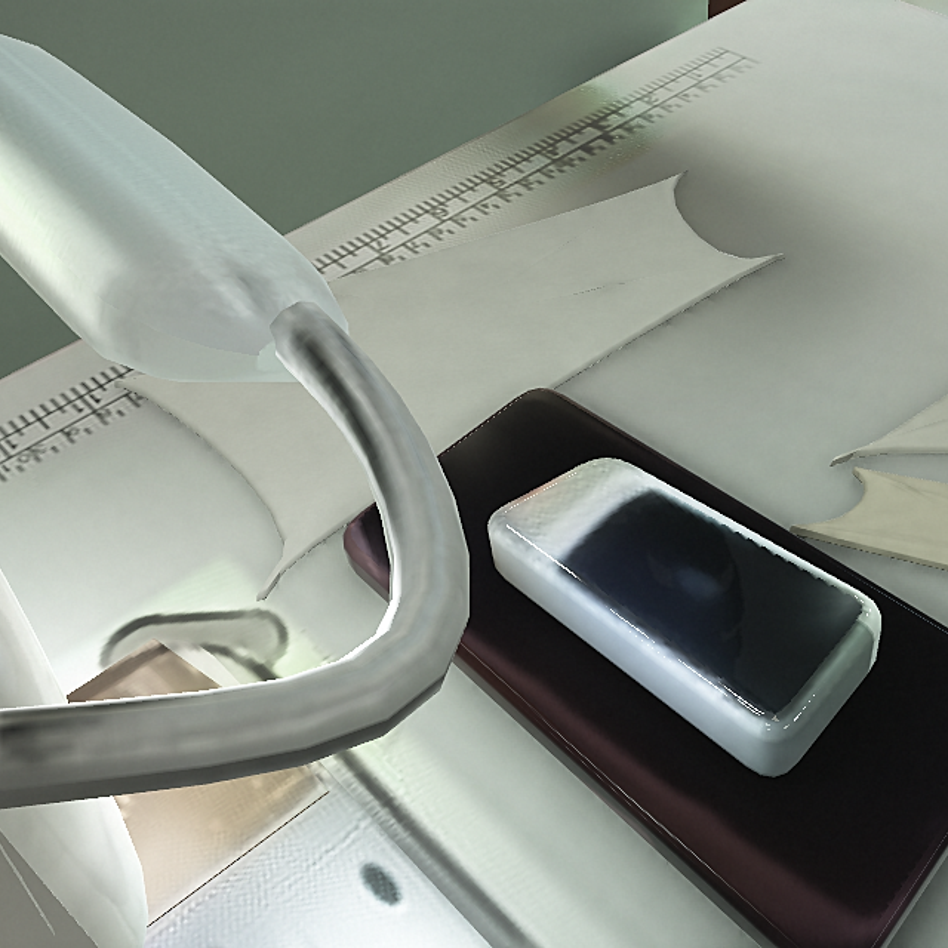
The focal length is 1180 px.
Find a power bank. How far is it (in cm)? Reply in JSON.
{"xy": [677, 628], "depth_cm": 23.5}
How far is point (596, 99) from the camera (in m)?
0.451
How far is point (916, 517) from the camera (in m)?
0.287
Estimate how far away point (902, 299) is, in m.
0.353
